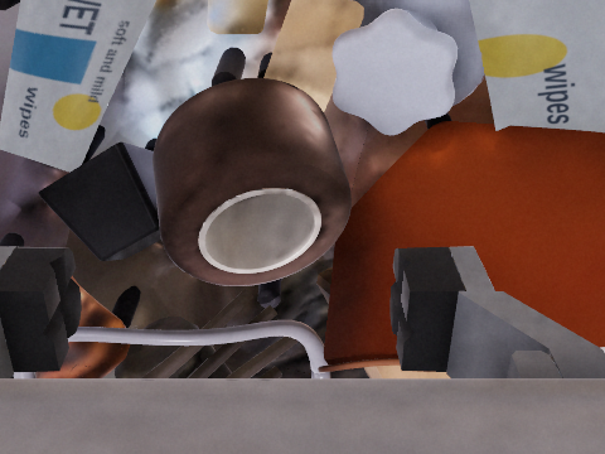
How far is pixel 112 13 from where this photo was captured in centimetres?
16.5

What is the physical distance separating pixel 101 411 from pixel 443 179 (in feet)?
0.411

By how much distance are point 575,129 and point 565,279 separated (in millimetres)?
40

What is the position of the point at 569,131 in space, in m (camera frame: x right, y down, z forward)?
(0.068, -0.024, 0.179)

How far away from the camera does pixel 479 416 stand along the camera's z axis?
0.079 m

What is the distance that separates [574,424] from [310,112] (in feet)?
0.346

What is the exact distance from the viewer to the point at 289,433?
0.077 m

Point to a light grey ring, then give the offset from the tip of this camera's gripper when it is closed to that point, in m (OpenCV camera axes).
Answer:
(301, 336), offset (0.013, 0.021, 0.058)

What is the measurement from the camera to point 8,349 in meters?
0.121

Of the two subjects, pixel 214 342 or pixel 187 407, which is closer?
pixel 187 407

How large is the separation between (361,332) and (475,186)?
4.8 centimetres

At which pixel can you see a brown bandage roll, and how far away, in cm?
(265,165), 15.1 cm

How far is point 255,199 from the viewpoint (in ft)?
0.620

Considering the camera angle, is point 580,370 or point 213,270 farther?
point 213,270

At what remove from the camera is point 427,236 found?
181 mm

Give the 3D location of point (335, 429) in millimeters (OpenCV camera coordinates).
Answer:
(4, 22, 77)

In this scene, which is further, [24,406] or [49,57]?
[49,57]

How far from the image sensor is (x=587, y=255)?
0.172 metres

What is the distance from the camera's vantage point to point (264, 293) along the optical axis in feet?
0.669

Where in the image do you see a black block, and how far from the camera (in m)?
[106,223], 0.186 m
